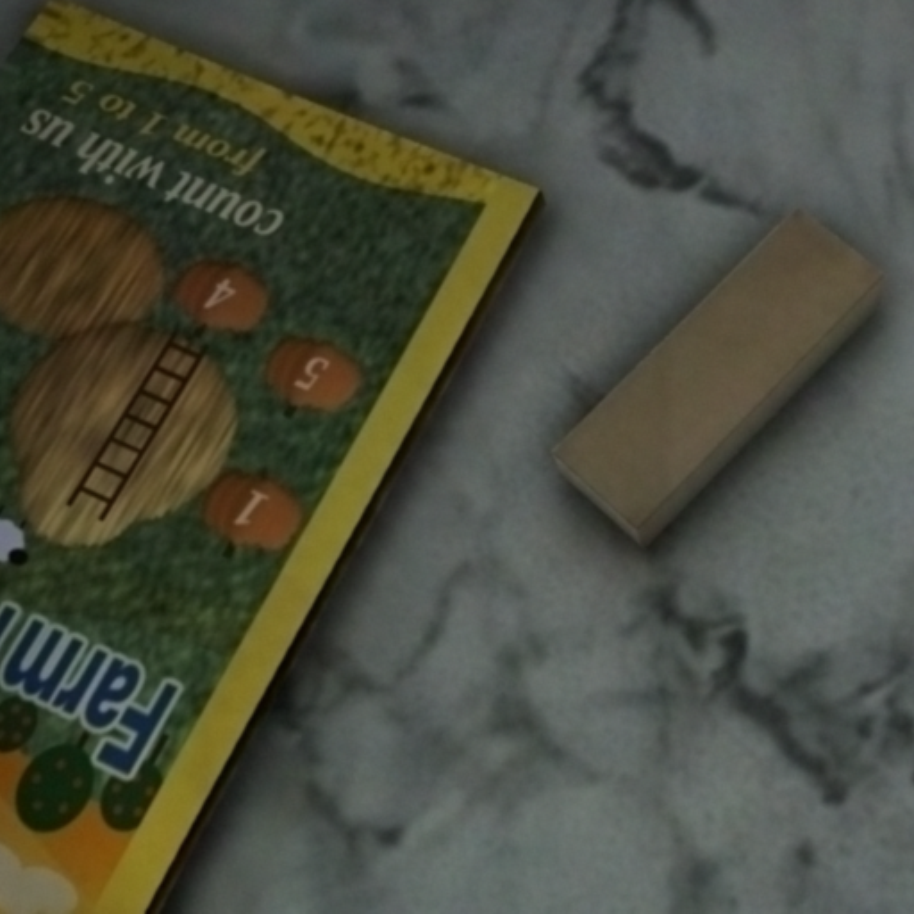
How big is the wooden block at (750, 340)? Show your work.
Actual size ≈ 7.7 cm
Edge pixels: (594, 503), (845, 243)
Size in the image = √((845 - 594)² + (503 - 243)²) = 361 px
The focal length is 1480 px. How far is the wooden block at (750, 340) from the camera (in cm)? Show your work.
Depth = focal length × actual size / size in the image = 1480 × 7.7 / 361 = 31.6 cm
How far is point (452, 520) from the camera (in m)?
0.313
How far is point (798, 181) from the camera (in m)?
0.335
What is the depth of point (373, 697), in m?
0.300
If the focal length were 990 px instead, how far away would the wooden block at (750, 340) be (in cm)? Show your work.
Depth = focal length × actual size / size in the image = 990 × 7.7 / 361 = 21.1 cm
